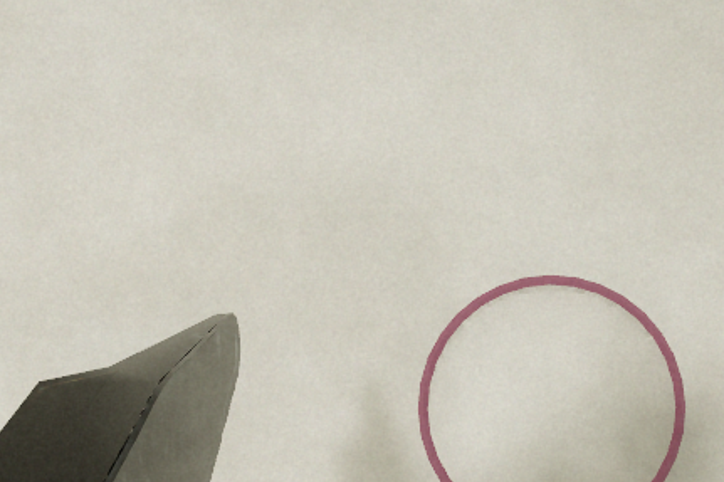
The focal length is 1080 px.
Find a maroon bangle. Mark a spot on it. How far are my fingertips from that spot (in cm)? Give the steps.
Where the fingertips would meet: at (505, 328), depth ≈ 13.6 cm
Maroon bangle: at (610, 294), depth ≈ 19.4 cm
Ahead = object depth - fingertip depth = 19.4 - 13.6 = 5.8 cm
Right of the fingertips ≈ 2.3 cm
Down from the fingertips ≈ -1.0 cm
Distance = sqrt(ahead^2 + right^2 + down^2) = sqrt(5.8^2 + 2.3^2 + (-1.0)^2) = 6.3 cm
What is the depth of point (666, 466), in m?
0.193
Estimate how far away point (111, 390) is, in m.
0.099
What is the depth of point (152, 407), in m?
0.096
